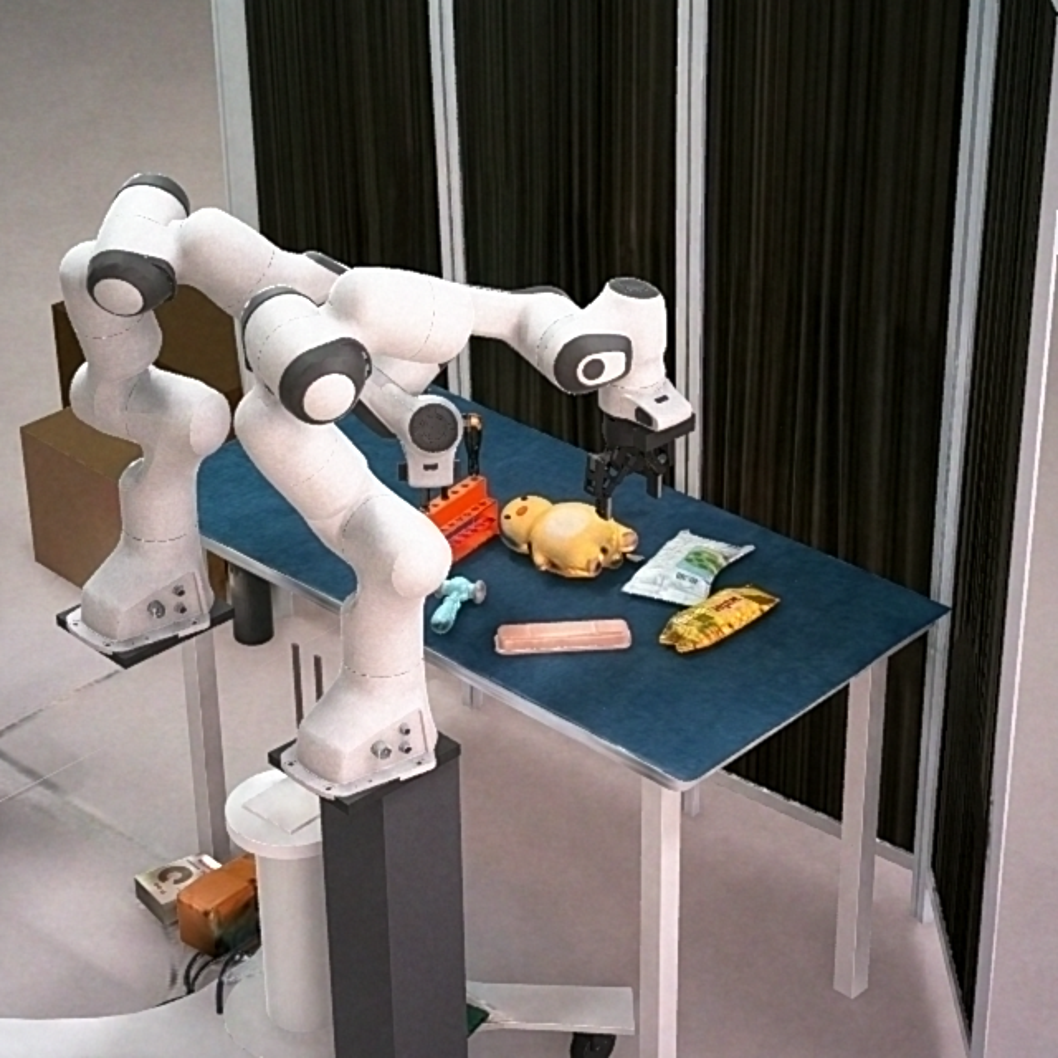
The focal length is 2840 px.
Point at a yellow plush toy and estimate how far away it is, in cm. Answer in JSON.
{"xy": [579, 549], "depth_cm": 426.9}
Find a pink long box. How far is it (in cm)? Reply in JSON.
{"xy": [526, 638], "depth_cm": 413.0}
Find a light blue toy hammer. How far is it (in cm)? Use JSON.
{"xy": [467, 589], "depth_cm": 424.3}
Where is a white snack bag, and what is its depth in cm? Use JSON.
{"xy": [690, 557], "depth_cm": 430.5}
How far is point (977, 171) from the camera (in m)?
4.060
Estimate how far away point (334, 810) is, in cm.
396.6
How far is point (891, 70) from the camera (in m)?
4.106
